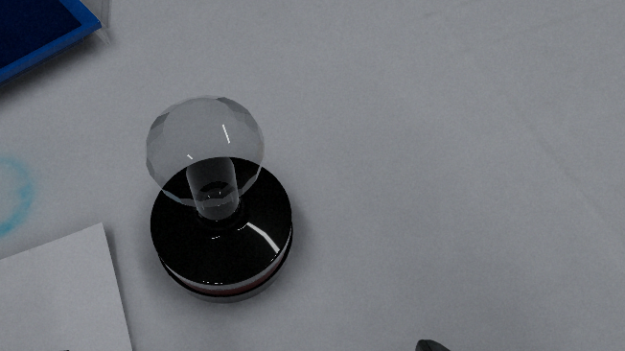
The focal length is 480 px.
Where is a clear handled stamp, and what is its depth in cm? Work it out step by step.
Location: (202, 226)
Edge pixels: (156, 199), (284, 189)
Span in pixels = sqrt((284 - 156)**2 + (199 - 189)**2) = 128 px
Real span ~ 4.8 cm
Depth = focal length * real span / span in pixels = 480 * 4.8 / 128 = 18.0 cm
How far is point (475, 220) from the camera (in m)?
0.196
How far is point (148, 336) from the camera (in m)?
0.178
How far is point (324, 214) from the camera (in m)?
0.200
